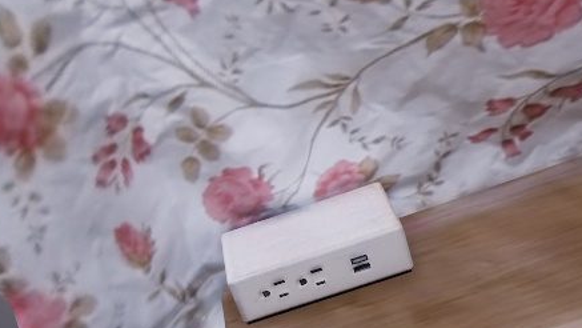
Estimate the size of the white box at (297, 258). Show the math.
Real size ≈ 14.0 cm
Opposite edges: (227, 282), (401, 224)
Apparent size = √((401 − 227)² + (282 − 224)²) = 183 px
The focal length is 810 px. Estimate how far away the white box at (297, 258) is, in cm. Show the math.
Depth = focal length × real size ÷ apparent size = 810 × 14.0 ÷ 183 = 62.0 cm
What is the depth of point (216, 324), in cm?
71.4
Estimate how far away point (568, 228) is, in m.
0.61
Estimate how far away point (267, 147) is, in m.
0.64
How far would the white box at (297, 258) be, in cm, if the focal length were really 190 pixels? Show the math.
Depth = focal length × real size ÷ apparent size = 190 × 14.0 ÷ 183 = 14.5 cm
